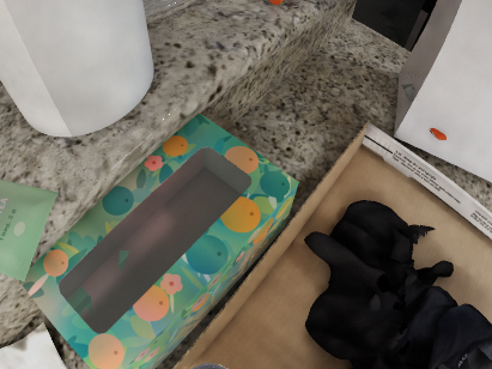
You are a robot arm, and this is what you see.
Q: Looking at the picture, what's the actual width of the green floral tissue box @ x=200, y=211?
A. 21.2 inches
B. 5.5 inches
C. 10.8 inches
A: B
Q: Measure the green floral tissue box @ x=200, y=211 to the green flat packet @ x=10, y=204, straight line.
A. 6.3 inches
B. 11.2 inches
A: A
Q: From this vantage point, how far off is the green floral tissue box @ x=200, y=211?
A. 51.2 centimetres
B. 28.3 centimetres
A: B
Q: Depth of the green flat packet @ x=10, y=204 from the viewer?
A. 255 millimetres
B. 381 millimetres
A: A
